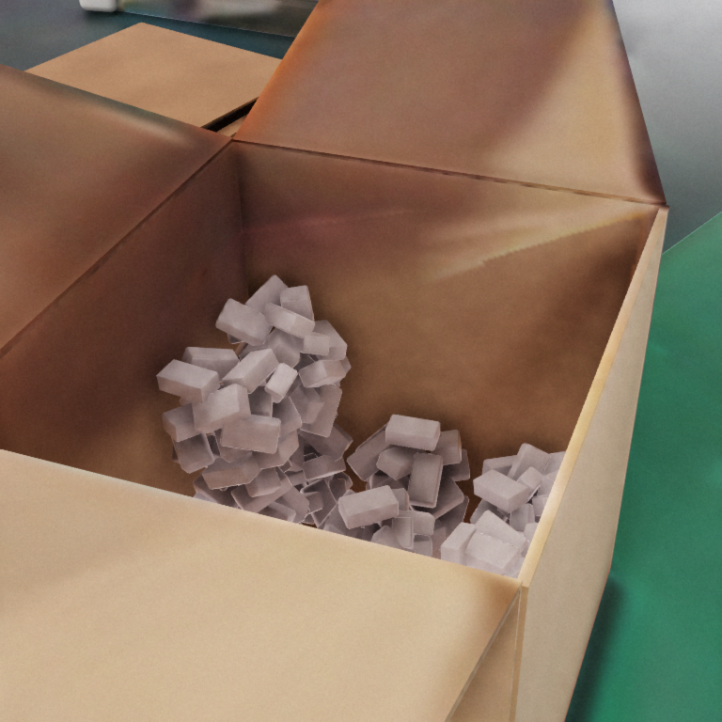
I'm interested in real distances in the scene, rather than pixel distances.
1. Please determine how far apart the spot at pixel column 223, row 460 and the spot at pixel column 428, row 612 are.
14.9cm.
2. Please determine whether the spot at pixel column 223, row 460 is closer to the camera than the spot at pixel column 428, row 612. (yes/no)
No.
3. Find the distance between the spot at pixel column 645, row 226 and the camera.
31.2cm.
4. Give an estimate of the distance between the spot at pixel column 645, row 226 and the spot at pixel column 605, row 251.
1.4cm.
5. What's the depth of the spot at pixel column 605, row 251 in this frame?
32.1cm.
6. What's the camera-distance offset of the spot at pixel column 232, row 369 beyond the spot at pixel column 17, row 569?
12.8cm.
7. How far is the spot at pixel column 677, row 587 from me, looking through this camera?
38.2cm.
